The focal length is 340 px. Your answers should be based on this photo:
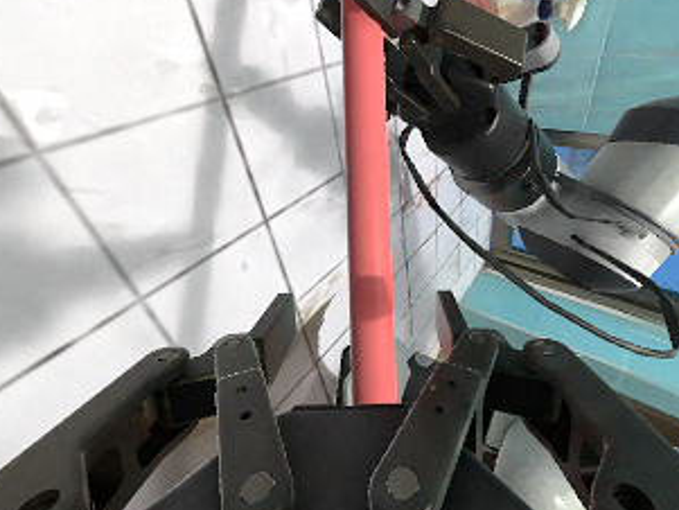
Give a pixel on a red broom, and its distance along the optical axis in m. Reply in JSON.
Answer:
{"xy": [364, 206], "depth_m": 0.177}

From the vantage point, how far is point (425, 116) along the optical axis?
0.235m

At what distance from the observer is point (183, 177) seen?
34.3cm

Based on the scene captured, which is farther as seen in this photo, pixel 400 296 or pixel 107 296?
pixel 400 296

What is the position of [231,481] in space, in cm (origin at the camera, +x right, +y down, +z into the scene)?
(-1.7, 3.9, 6.9)

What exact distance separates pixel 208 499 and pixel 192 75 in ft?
1.112

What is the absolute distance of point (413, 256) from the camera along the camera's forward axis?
78.6 centimetres

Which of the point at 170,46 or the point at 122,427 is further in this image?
the point at 170,46

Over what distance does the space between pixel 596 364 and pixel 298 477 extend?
118.8cm

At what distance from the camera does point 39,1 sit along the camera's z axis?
23.4 cm

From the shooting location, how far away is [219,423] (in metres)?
0.084

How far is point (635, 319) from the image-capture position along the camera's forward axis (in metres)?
0.988

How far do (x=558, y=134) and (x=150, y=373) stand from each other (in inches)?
32.41

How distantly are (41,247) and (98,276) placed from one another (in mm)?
46

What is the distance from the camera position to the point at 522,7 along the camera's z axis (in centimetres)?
51.1

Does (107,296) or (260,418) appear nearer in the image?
(260,418)

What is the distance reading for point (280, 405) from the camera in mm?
583

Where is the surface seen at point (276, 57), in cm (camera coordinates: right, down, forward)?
(-6.2, -22.7, 36.3)
